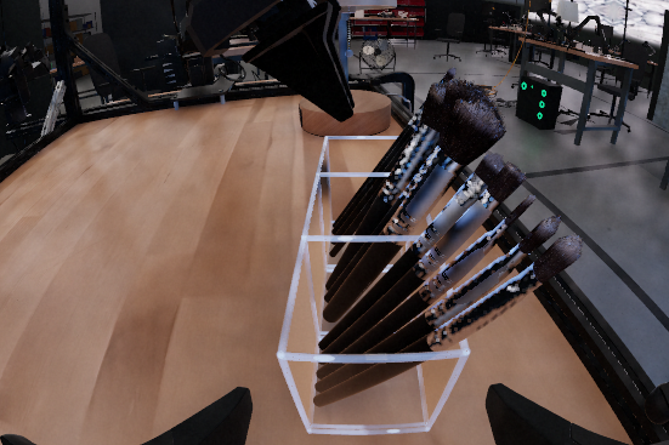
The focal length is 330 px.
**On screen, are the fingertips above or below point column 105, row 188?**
below

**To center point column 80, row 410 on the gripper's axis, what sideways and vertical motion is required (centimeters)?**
left: 16.3, down: 5.8

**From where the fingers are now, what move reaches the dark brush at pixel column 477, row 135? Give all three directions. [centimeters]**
right: 4.2, up: 9.0, forward: 3.5

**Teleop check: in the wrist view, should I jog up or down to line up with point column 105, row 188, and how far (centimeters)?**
up: 4.9

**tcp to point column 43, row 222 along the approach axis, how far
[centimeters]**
16.7

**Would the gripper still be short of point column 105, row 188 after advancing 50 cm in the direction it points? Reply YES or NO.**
NO

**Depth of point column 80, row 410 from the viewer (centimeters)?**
10.6

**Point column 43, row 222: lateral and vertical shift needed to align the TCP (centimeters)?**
left: 36.8, up: 1.4

